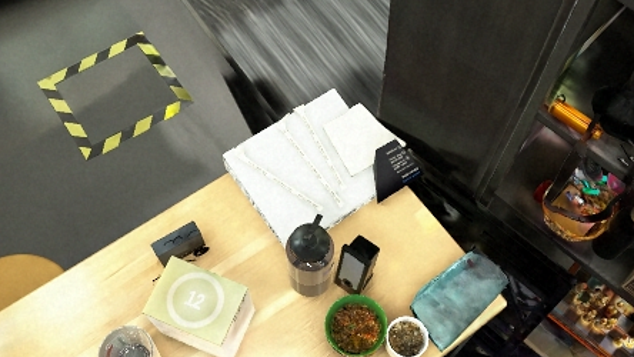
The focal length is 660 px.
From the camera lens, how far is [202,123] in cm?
269.5

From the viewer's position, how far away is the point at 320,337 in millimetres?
1313

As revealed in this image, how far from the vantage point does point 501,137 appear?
1520 millimetres

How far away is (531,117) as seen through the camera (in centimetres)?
141.9

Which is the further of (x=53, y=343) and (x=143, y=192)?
(x=143, y=192)

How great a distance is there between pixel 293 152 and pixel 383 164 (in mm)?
199

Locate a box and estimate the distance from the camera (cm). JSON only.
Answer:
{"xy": [216, 303], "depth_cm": 118.6}

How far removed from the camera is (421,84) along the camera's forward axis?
1.66 metres

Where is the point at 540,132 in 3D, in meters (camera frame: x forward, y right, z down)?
(1.830, 0.623, -0.129)

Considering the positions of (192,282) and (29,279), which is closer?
(192,282)

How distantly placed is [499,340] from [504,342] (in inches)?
3.02

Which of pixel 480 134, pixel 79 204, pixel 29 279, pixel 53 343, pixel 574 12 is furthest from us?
pixel 79 204

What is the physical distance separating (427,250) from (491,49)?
0.44m

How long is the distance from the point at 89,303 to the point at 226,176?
15.19 inches

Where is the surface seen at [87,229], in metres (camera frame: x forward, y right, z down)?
(2.478, -0.850, 0.188)

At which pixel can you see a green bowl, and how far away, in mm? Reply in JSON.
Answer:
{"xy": [329, 329], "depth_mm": 1284}

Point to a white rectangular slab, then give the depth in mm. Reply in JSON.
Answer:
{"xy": [364, 136], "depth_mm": 1452}

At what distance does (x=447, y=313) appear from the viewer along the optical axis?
1306 millimetres

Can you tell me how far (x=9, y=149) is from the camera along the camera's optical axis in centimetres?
263.0

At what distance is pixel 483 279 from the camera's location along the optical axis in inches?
52.52
